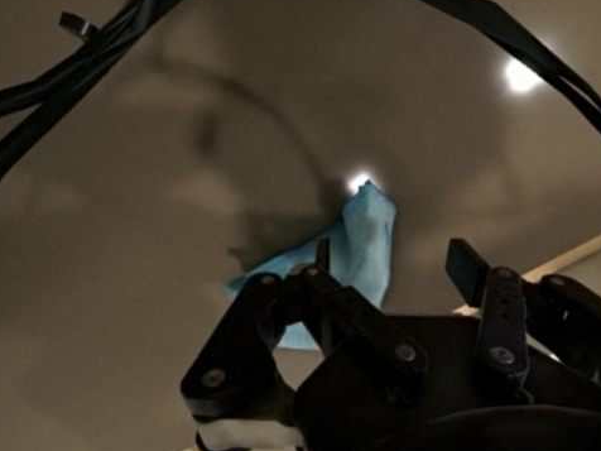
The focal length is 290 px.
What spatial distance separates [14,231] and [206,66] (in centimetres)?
22.9

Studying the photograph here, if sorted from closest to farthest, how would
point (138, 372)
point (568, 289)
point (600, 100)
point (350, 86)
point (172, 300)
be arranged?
point (600, 100), point (568, 289), point (350, 86), point (172, 300), point (138, 372)

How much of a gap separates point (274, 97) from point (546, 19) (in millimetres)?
190

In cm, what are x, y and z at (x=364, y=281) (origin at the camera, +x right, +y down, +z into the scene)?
(5.9, 5.1, 24.6)

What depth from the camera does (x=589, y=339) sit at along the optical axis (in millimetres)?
83

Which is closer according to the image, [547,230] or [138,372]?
[547,230]

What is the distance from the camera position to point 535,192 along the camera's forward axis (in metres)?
0.221

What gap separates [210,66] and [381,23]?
12.0 centimetres

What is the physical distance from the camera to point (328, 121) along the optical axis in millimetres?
220

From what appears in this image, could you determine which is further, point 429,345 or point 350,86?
point 350,86

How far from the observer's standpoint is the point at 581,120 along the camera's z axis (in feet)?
0.649

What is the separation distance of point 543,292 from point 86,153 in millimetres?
312

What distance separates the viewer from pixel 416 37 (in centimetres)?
19.4

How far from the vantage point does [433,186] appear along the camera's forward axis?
229 millimetres

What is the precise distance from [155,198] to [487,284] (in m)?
0.252

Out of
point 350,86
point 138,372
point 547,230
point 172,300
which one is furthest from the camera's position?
point 138,372

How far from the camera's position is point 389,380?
6.8 centimetres

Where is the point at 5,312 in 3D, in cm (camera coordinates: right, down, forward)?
(-29.5, 9.1, 32.5)

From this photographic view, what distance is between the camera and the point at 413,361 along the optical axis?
67 mm

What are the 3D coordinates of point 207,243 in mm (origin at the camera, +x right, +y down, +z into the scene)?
(-81, 18, 271)

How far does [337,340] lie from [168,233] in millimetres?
216

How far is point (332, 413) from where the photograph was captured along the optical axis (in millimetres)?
64

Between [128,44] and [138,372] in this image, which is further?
[138,372]
